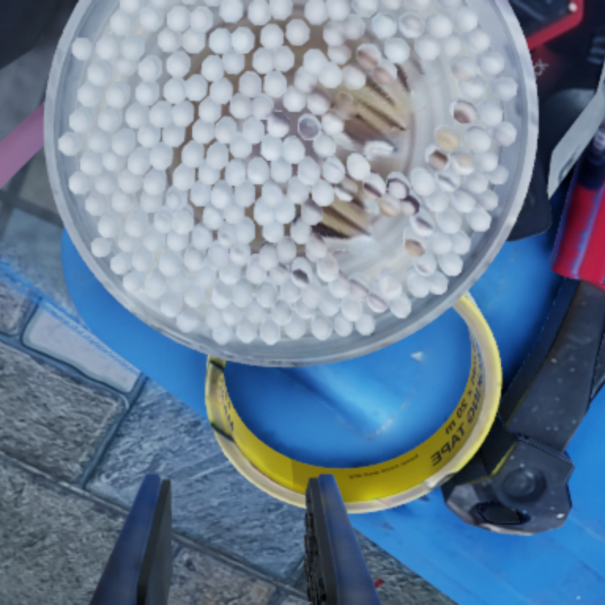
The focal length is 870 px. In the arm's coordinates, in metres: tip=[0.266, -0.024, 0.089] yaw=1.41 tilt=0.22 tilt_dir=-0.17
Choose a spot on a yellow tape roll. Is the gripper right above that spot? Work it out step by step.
Yellow tape roll: pixel (475, 411)
Where the gripper would land: (242, 378)
Offset right in the picture ≈ 0.071 m
Offset up in the picture ≈ -0.003 m
Picture right, in the arm's axes = (cos(yaw), sin(yaw)) = (cos(1.41), sin(1.41)) = (0.160, 0.987)
Picture up, in the arm's axes = (-sin(yaw), cos(yaw)) = (-0.987, 0.160)
Move = offset right · picture right + offset up · picture up = 0.071 · (0.160, 0.987) + (-0.003) · (-0.987, 0.160) = (0.014, 0.070) m
New position = tip + move = (0.266, -0.024) + (0.014, 0.070) = (0.280, 0.046) m
Length of the move = √(0.014² + 0.070²) = 0.071 m
Lined up (within 0.02 m)? 0.071 ≥ 0.02, so no
